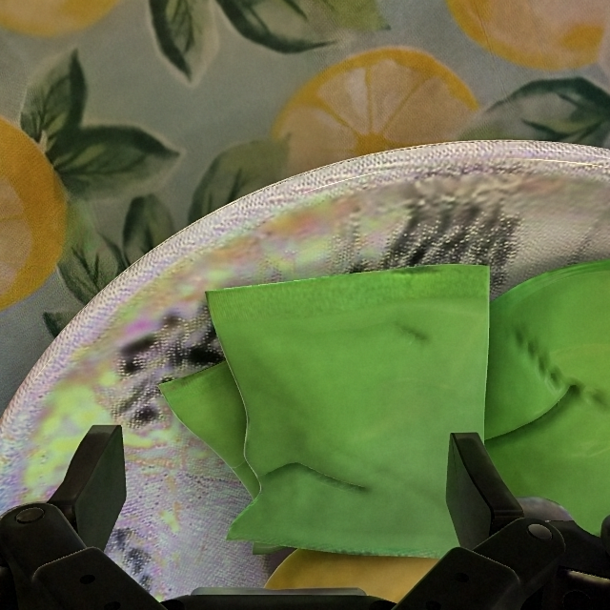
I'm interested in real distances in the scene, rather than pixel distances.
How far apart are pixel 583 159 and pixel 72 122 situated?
0.562ft

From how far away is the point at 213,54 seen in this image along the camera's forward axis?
243 mm

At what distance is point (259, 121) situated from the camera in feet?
0.815

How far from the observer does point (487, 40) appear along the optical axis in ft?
0.789

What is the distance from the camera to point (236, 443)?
0.784 ft

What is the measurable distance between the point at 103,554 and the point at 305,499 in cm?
11.2

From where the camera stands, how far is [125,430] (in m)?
0.236

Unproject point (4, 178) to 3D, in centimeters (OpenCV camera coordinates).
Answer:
(-10.9, -4.6, 24.8)

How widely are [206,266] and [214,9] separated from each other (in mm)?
100

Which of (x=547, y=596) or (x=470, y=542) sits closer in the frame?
(x=547, y=596)

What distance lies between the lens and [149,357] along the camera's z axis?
22.2 cm

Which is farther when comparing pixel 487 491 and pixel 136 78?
pixel 136 78

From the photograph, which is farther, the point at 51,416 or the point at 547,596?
the point at 51,416

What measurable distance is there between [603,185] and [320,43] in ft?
0.362

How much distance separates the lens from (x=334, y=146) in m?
0.250

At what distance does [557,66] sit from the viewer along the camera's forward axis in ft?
0.793

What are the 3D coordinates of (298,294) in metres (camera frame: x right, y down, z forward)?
(-0.002, -0.003, 0.210)
